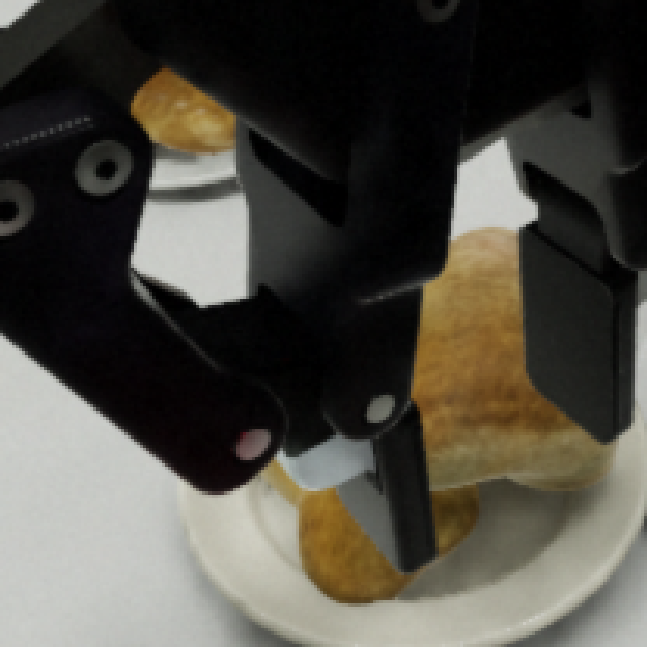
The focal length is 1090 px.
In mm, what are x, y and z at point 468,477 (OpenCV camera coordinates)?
(39, 41, 299)

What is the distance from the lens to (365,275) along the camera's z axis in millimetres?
125

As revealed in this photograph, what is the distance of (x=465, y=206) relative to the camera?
471mm

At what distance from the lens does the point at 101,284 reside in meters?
0.11

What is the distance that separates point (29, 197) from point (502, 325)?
21.8 cm

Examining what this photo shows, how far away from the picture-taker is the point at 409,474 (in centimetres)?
16.0

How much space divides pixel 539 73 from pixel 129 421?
0.208 ft

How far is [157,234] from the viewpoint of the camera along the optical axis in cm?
48.4

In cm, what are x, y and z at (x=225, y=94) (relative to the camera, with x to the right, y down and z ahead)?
(-1.0, -2.4, 11.1)

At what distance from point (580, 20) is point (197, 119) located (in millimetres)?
390

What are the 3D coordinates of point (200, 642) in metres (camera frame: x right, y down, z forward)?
(-0.036, 0.092, 0.332)

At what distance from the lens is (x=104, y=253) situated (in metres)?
0.11

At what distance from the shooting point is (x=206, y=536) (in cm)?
34.3

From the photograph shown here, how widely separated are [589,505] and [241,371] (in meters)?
0.23

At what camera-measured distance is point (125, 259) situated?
110 mm

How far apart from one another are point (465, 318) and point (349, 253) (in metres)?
0.18

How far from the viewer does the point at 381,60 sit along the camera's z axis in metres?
0.11
